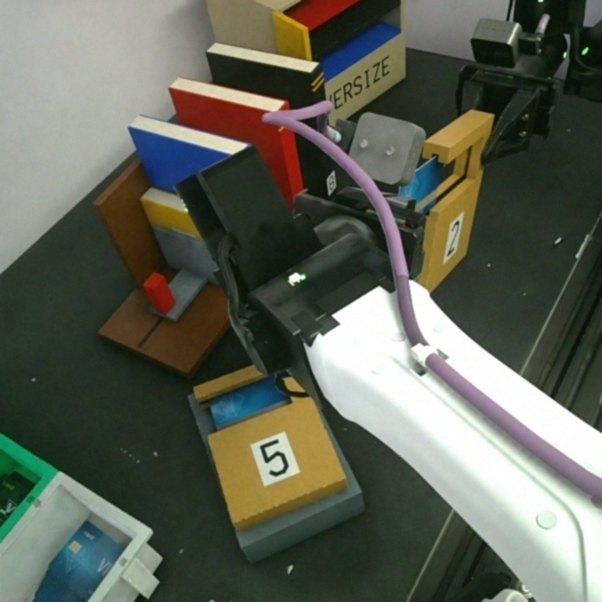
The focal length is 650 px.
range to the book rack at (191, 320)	82.4 centimeters
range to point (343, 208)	46.8 centimeters
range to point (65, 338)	85.2 centimeters
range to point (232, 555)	65.0 centimeters
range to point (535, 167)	93.3 centimeters
